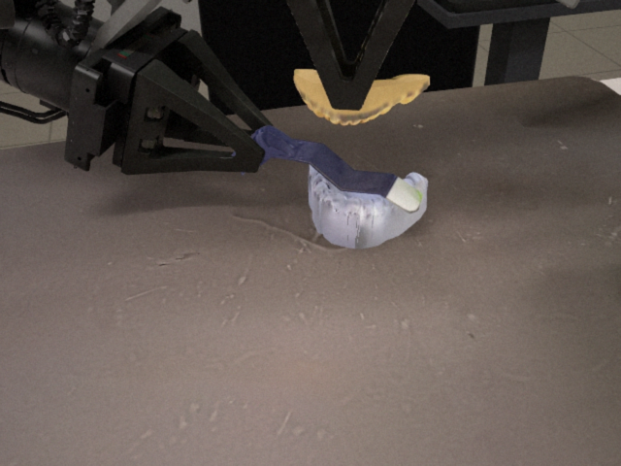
1. Could you work out the distance between the dark blue strip at (321, 163) and the spot at (372, 53) (inches)?
approx. 3.5 inches
2. Who's farther from the camera here, the spot at (290, 337) or the dark blue strip at (321, 163)?
the dark blue strip at (321, 163)
3. How far into the scene is the spot at (205, 70), counting from the camera (inches)?
approx. 15.6 inches
4. how far the spot at (149, 400) from the spot at (462, 211)
Measure in inches.
approx. 8.6 inches
5. Report the depth value at the spot at (149, 400). Measure in inches.
approx. 11.9 inches
6. Give me the direct distance from the spot at (205, 70) to the spot at (290, 337). Measure in inches.
approx. 6.6 inches
